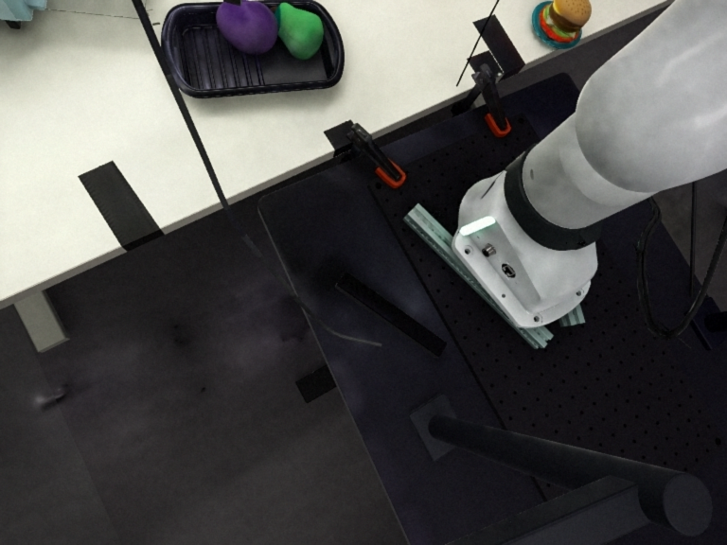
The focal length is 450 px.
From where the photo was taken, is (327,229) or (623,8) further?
(623,8)

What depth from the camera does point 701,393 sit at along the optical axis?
71.0cm

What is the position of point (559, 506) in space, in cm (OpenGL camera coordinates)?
(11.4, -13.6, -26.0)

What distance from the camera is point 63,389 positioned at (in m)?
1.198

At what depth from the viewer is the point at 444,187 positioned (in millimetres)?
683

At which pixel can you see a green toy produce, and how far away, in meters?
(300,23), 0.635 meters

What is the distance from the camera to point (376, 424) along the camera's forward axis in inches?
23.50

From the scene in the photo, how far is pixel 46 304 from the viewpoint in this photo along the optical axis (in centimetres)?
114.5

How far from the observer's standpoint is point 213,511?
120.6 centimetres

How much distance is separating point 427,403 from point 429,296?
0.490 ft

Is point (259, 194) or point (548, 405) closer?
point (548, 405)

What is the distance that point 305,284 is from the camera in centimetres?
61.9

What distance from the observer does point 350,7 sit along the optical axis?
0.732 m

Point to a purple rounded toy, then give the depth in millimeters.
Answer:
[253,20], 613 millimeters

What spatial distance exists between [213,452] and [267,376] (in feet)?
0.813

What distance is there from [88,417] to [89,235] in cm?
85.0

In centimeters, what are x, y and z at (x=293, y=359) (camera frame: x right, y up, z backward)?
(-20.8, -25.9, -133.6)

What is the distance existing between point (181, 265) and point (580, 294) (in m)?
1.098

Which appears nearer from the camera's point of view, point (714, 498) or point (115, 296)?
point (714, 498)
